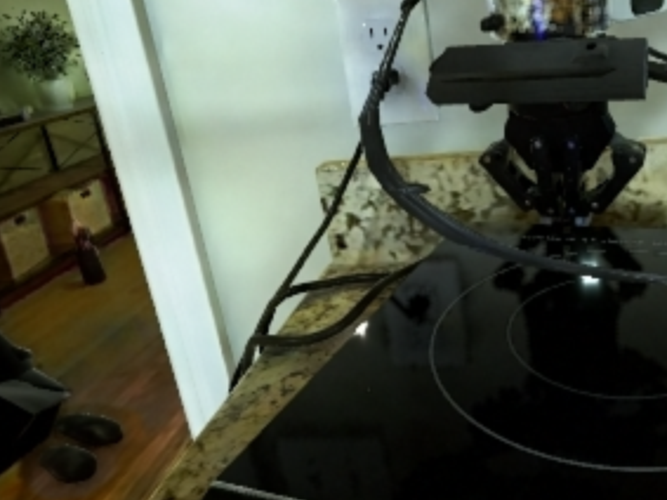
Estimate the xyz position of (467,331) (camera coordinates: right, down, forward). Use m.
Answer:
(0.078, 0.045, 0.345)

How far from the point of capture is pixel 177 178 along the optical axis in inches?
25.20

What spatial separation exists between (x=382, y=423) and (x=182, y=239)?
420 mm

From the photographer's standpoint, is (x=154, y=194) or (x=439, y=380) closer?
(x=439, y=380)

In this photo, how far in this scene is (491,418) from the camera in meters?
0.275

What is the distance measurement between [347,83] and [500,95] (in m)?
0.238

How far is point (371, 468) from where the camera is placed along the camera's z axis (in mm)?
268

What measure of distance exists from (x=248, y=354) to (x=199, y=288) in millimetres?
183

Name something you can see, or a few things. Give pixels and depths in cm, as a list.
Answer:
- slipper (97, 435): 208.1 cm

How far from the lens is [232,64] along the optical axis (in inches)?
23.25

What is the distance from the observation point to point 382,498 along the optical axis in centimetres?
25.1

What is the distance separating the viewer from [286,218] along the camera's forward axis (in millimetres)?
640

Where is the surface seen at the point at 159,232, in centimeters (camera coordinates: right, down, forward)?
(-16.4, -2.3, 67.4)

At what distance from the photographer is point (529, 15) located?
36.1 cm

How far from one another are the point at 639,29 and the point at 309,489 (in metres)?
0.429

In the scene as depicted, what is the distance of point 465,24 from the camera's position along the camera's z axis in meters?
0.506
